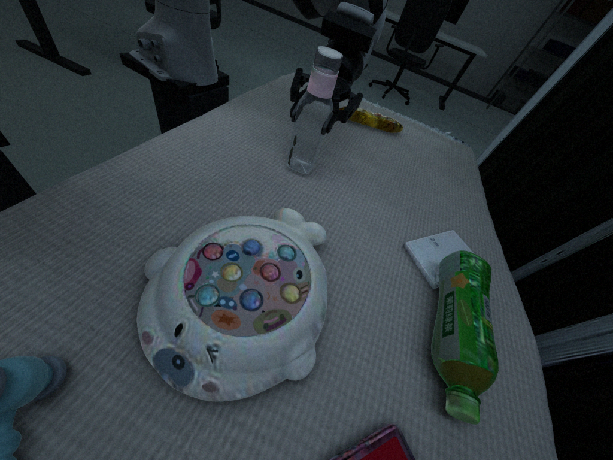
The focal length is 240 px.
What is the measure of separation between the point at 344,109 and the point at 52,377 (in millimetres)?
501

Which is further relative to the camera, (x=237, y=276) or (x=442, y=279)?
(x=442, y=279)

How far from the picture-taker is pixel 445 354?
0.928ft

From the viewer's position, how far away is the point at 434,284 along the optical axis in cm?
39.2

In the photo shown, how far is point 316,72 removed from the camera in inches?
14.44

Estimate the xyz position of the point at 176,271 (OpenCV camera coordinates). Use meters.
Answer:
(-0.142, 0.045, 0.259)

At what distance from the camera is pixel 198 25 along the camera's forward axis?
535mm

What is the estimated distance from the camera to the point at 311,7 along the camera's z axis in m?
0.461

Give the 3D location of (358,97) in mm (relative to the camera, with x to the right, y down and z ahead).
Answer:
(96, -244, 440)

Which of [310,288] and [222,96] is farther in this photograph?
[222,96]

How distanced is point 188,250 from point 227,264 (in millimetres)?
48

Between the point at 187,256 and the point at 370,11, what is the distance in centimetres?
52.7

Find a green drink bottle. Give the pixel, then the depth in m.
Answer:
(460, 368), 0.267 m

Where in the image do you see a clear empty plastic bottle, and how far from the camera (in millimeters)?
[309,136], 432 millimeters

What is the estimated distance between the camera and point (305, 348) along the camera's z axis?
0.254 m

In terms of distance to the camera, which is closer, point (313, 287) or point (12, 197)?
point (313, 287)

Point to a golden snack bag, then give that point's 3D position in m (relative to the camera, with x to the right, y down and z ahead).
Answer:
(390, 127), at (0.263, -0.324, 0.748)

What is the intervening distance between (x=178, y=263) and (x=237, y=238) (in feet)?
0.235

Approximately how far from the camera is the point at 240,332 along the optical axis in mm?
234

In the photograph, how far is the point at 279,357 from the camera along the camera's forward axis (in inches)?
9.32
